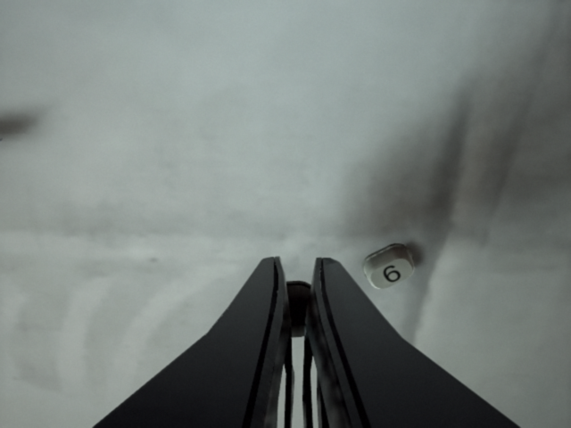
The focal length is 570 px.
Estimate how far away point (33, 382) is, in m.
0.142
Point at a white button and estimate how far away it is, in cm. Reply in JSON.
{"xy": [375, 268], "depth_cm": 12.4}
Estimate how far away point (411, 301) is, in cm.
13.4
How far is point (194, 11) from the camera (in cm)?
9.9
